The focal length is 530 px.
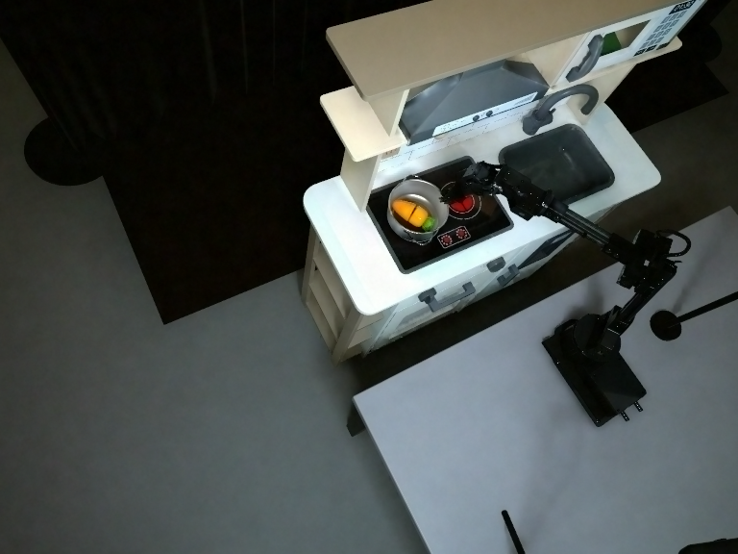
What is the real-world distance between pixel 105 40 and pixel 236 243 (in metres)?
0.624

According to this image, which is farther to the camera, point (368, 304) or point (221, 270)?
point (221, 270)

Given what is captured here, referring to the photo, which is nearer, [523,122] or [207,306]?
[523,122]

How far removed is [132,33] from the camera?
1368 mm

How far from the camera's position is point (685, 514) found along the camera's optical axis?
1064 mm

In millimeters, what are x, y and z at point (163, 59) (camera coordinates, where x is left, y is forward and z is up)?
(606, 1562, 643)

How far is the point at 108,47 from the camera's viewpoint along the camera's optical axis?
1387mm

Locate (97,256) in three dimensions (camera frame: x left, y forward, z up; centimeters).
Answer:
(77.3, 150.8, 5.9)

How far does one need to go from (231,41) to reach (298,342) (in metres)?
0.915

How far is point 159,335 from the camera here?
145.4 centimetres

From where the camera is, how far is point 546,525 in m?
1.012

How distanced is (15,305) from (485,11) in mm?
1377

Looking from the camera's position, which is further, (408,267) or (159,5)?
(159,5)

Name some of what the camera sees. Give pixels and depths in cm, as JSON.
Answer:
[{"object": "tap spout", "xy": [578, 90], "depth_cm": 109.8}, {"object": "microwave door", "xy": [647, 39], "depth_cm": 93.3}]

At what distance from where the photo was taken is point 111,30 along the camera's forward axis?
1325 millimetres

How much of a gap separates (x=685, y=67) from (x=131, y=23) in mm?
2107

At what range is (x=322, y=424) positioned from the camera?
4.714ft

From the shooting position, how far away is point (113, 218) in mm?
1557
